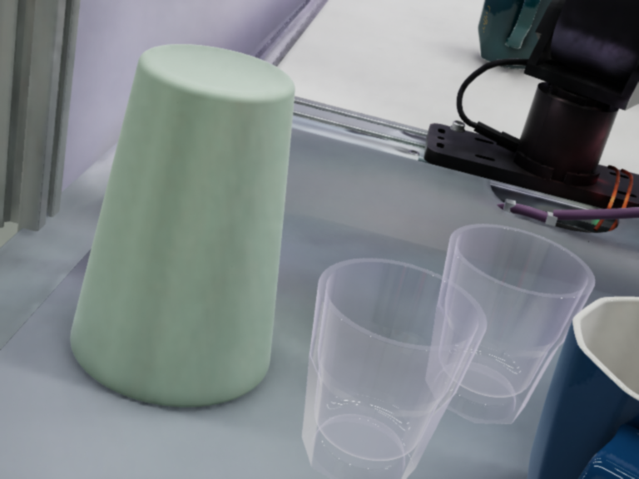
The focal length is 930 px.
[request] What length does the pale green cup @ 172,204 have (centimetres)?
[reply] 14.4 centimetres
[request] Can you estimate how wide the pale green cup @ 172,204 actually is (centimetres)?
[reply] 7.2 centimetres
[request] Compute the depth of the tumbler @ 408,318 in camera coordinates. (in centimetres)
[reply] 37.5 centimetres
